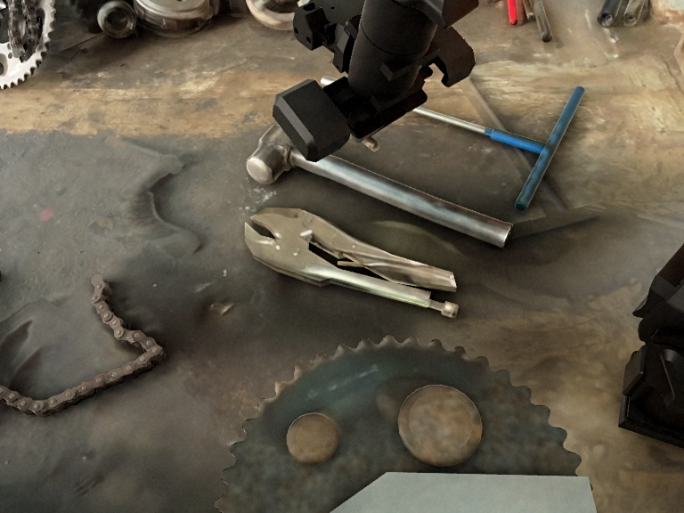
(1) How far into the scene is the rusty chain at (100, 295), counting from the camera?
[A] 27.5 cm
[B] 55.3 cm
[C] 111.1 cm
Solution: [B] 55.3 cm
(2) distance from the rusty chain at (100, 295) to the steel hammer at (278, 149)?
[A] 76.1 cm
[B] 51.5 cm
[C] 23.6 cm
[D] 34.8 cm
Solution: [C] 23.6 cm
(3) Now find how far the spot at (357, 424) is from the locking pliers at (309, 269).
[A] 51.4 cm
[B] 93.3 cm
[C] 28.3 cm
[D] 169.4 cm
Solution: [C] 28.3 cm
(4) Say the depth of the spot at (671, 438).
[A] 25.3 cm
[B] 81.6 cm
[C] 45.5 cm
Solution: [C] 45.5 cm
